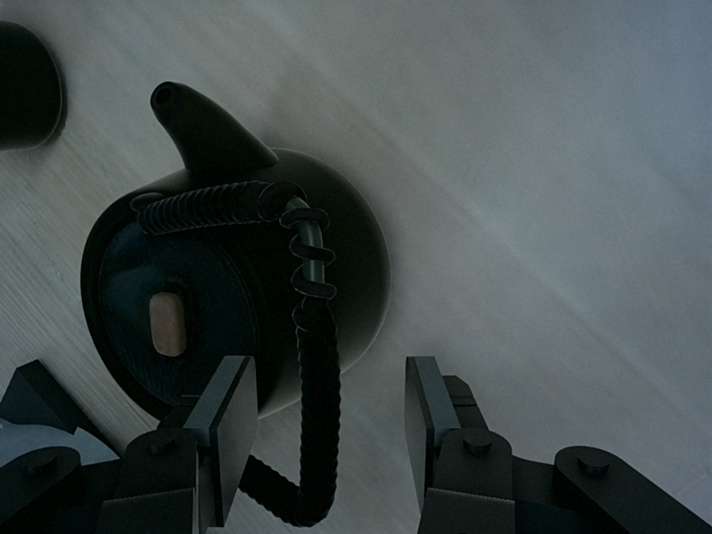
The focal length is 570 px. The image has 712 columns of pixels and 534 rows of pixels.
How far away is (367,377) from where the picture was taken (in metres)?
0.229

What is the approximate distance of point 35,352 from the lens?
1.068 feet

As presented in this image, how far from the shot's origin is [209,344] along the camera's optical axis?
16.9 cm

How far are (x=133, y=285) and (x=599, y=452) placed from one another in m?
0.139

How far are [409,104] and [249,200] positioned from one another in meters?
0.088

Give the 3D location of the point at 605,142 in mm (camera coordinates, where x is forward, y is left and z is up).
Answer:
(170, -74, 37)

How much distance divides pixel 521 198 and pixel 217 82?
12.6 centimetres

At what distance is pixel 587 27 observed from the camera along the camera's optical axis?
0.539 feet

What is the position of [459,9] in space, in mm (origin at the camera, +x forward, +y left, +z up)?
(178, -32, 80)

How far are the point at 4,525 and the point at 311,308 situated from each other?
0.063 metres

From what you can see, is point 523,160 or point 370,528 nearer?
point 523,160

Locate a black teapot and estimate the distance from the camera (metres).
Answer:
(314, 303), 0.121 metres

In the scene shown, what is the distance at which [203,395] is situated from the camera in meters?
0.121

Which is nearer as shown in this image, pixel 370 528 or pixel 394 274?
pixel 394 274

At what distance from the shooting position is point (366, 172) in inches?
8.12

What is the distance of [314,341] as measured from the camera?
0.394 ft

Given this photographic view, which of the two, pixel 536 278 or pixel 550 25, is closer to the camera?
pixel 550 25

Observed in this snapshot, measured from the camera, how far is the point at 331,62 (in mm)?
202
